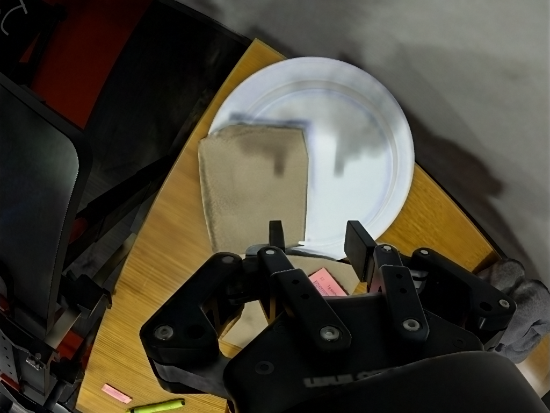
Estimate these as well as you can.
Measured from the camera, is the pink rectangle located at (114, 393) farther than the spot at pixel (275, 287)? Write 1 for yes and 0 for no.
1
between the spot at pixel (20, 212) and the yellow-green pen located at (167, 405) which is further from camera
The yellow-green pen located at (167, 405).
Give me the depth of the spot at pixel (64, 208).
Around 14.8 centimetres.
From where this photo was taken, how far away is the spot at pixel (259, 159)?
Around 21.9 centimetres.
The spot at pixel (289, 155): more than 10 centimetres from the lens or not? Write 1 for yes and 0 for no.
1
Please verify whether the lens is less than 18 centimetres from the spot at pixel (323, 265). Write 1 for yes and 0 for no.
0
